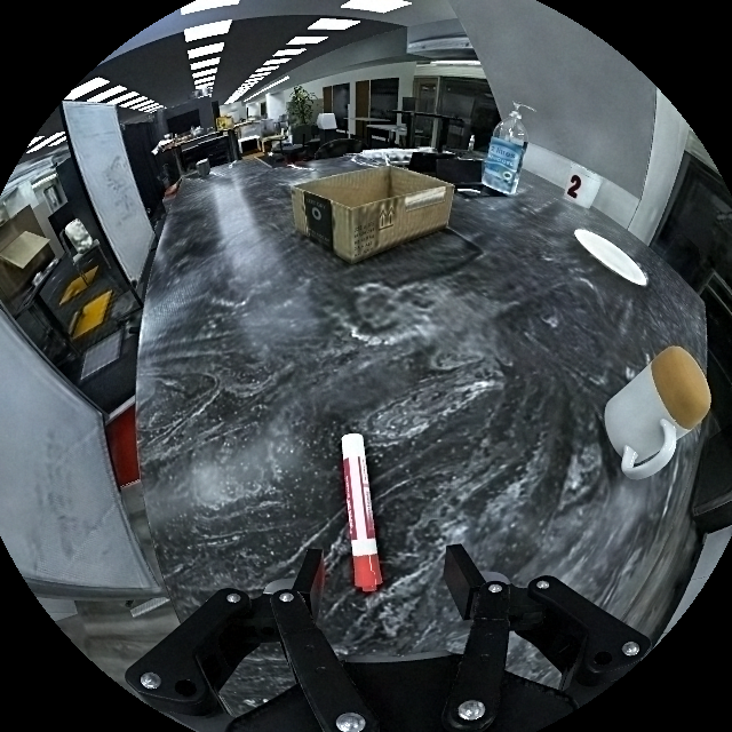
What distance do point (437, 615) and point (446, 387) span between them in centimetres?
20.0

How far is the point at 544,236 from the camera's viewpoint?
492mm

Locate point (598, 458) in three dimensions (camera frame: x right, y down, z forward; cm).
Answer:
(24.0, 9.5, 20.4)

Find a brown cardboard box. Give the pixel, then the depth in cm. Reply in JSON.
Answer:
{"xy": [384, 212], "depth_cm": 34.2}

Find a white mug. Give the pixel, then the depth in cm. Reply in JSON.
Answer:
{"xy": [665, 399], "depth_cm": 14.3}

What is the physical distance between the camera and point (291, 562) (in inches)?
6.44

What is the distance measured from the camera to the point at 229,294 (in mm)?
337

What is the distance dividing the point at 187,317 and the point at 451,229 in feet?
1.52

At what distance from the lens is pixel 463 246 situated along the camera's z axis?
0.42 m

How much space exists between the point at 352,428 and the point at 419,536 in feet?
0.34

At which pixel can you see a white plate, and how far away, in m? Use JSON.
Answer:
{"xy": [602, 251], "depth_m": 0.499}

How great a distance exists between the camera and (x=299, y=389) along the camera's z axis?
0.25m

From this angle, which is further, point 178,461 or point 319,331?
point 319,331

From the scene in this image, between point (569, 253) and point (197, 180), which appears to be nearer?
point (569, 253)

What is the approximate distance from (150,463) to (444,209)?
54.9 cm

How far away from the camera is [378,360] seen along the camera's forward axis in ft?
0.90

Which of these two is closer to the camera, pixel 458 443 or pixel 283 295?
pixel 458 443

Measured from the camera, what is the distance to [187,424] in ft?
0.74

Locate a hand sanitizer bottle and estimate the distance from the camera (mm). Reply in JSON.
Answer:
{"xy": [508, 141], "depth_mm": 529}

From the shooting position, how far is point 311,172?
2.311 feet

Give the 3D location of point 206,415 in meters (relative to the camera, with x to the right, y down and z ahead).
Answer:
(-0.152, 0.047, 0.232)
